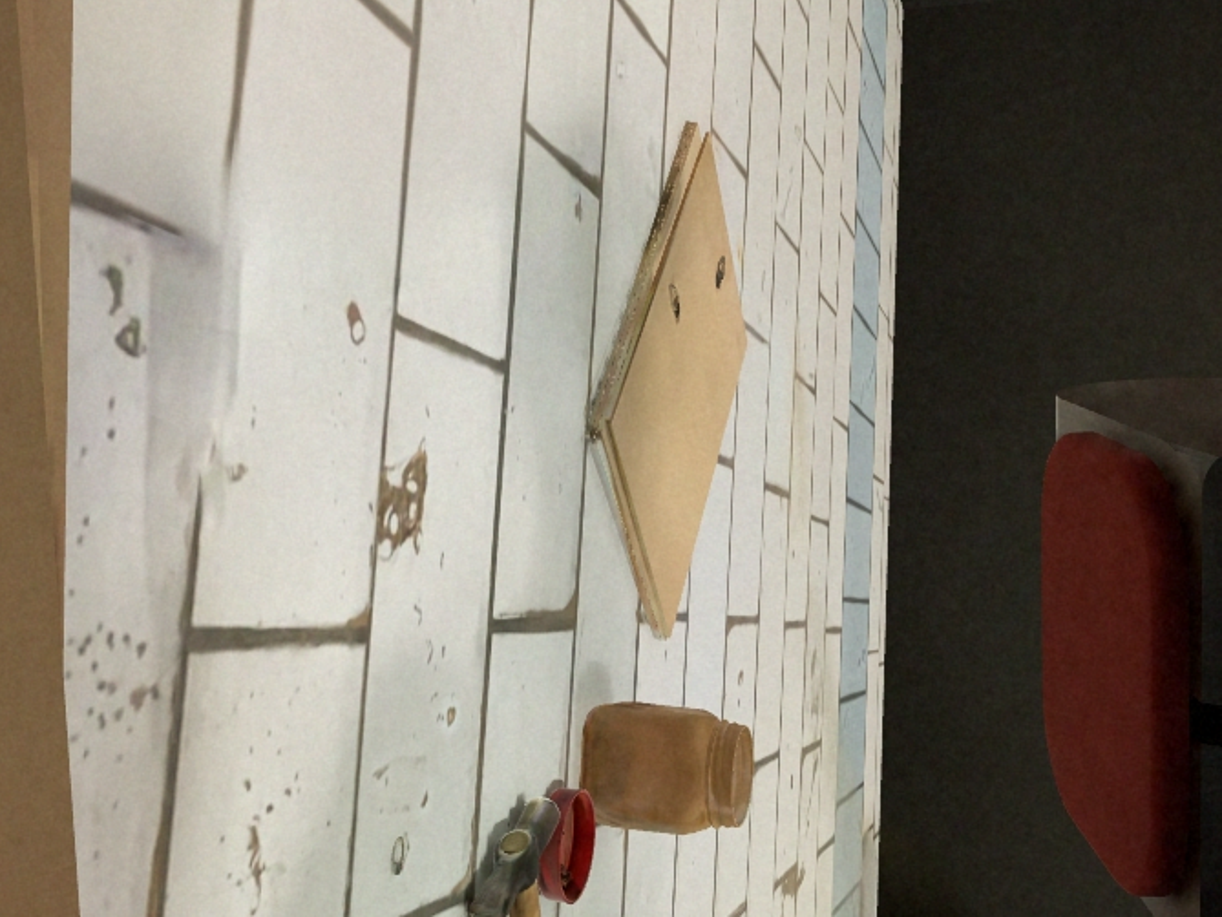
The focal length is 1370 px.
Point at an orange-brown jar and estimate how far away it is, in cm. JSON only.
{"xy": [685, 748], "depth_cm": 80.8}
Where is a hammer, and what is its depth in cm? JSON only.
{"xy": [517, 886], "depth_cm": 69.4}
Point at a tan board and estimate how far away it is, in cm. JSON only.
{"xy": [676, 357], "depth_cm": 98.3}
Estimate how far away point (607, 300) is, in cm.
87.7
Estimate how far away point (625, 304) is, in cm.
91.3
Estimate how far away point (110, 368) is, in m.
0.424
